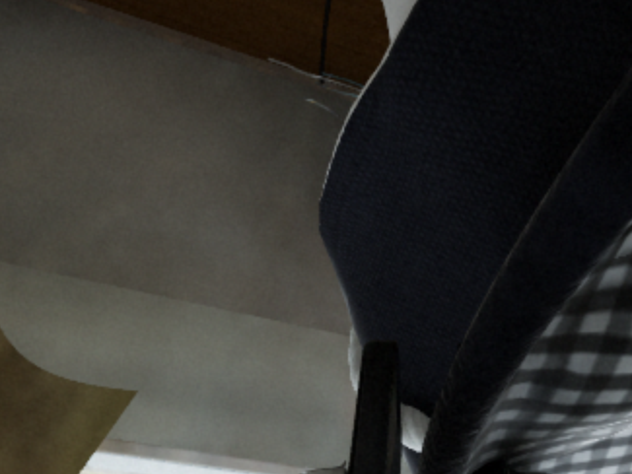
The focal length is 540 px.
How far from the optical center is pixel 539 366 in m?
0.07

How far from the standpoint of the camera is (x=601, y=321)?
6.1 centimetres

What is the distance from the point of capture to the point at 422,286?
151mm

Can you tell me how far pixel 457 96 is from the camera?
0.381ft

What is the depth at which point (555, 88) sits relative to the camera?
0.10 meters

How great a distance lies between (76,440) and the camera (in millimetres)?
355

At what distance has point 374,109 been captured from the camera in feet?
0.44

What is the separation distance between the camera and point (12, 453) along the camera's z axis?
34.9 centimetres

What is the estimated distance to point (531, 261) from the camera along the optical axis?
0.132 ft
